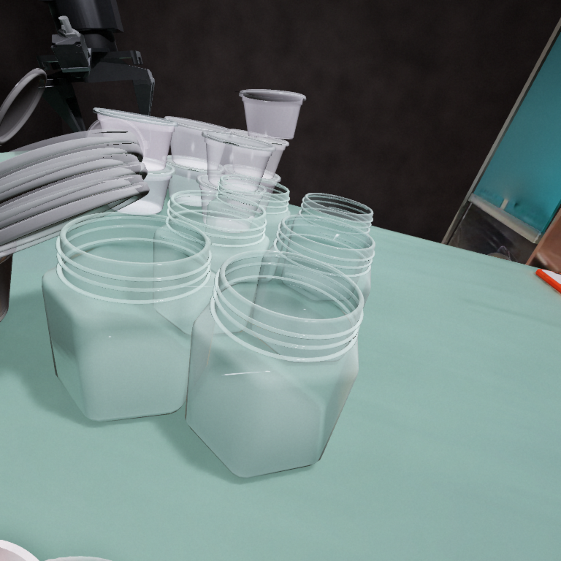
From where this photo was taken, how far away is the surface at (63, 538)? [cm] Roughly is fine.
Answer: 10 cm
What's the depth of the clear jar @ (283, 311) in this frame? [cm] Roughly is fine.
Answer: 16 cm
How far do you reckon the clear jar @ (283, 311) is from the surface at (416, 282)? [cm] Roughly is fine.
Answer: 21 cm
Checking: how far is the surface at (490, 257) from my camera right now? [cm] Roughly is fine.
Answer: 47 cm
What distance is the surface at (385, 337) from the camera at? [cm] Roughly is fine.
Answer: 23 cm
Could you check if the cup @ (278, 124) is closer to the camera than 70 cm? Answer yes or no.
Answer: yes
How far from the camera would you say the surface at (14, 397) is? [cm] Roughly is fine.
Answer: 13 cm
